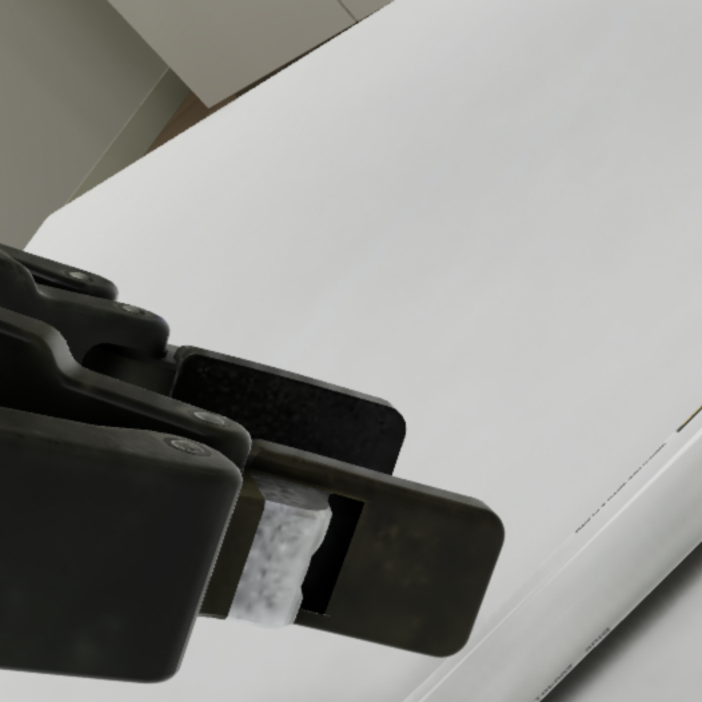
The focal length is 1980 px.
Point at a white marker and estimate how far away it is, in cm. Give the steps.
Location: (587, 574)
Opposite edges: (578, 527), (645, 595)
Size in the image = √((645 - 578)² + (595 - 527)²) = 95 px
Physical size ≈ 1.5 cm
Depth = focal length · physical size / size in the image = 1980 · 1.5 / 95 = 31.3 cm
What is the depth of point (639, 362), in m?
0.366
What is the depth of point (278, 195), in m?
0.601
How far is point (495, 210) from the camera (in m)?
0.471
